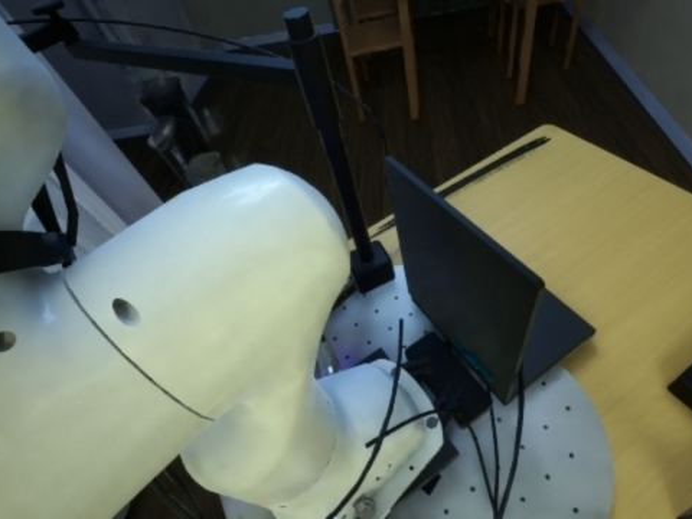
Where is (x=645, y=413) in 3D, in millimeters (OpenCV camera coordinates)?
(383, 196, 451)

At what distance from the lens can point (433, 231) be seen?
38.9cm

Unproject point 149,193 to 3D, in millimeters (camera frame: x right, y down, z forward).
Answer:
(-782, -267, 1630)

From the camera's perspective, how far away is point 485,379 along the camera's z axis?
492 mm

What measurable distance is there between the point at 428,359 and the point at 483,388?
8.4 cm

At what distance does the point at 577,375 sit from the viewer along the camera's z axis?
0.498m

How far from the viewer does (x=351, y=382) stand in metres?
0.430

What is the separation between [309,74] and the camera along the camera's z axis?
1.278 feet

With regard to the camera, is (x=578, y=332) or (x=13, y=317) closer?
(x=13, y=317)

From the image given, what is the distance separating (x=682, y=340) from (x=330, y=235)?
568 millimetres

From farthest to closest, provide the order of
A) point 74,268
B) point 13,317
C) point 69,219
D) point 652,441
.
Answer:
1. point 652,441
2. point 69,219
3. point 74,268
4. point 13,317

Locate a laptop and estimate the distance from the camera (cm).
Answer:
(436, 232), 38.4 cm

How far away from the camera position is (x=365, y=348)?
1.941ft

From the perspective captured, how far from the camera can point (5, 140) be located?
15.8cm

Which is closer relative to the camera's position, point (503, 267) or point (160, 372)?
point (160, 372)

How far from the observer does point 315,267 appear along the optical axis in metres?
0.206

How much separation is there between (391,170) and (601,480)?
1.406ft

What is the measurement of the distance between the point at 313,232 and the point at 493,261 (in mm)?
176
